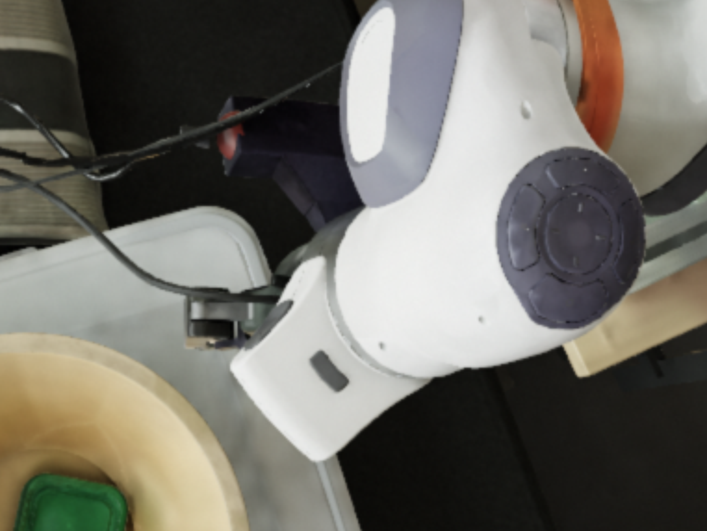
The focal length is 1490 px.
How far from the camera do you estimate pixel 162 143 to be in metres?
0.729

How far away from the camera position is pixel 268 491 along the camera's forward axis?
116.9 cm

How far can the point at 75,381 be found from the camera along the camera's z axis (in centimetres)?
107.5

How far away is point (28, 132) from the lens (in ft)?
3.983

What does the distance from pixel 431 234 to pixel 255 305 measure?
0.651 feet

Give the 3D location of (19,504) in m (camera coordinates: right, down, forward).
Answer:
(-0.257, 0.184, 1.138)

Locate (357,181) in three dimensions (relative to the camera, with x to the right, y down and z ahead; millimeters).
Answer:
(2, -37, 660)

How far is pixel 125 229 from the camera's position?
1.190 m

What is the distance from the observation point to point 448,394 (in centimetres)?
135.3

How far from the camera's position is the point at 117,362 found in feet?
3.384

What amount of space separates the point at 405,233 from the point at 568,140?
79mm

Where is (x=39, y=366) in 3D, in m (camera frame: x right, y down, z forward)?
(-0.224, 0.073, 1.056)

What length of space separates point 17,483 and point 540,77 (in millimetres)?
672

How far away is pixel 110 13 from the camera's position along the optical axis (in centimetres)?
135.9

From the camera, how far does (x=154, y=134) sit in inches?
53.14

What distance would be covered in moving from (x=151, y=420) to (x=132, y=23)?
0.445 m

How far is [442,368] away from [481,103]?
13.6 cm

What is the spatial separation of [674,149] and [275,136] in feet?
0.625
